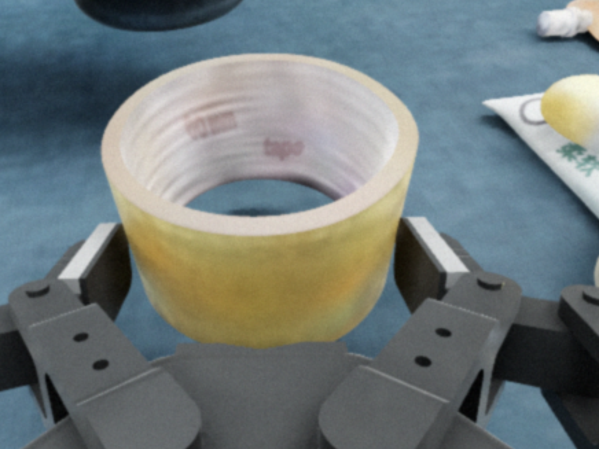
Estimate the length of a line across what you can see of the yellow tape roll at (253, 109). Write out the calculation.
True span ~ 7.5 cm
Edge pixels: (115, 201), (404, 201)
Span in pixels = 404 - 115 = 289 px
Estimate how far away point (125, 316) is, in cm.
18.9
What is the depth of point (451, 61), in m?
0.32
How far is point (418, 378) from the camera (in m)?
0.07
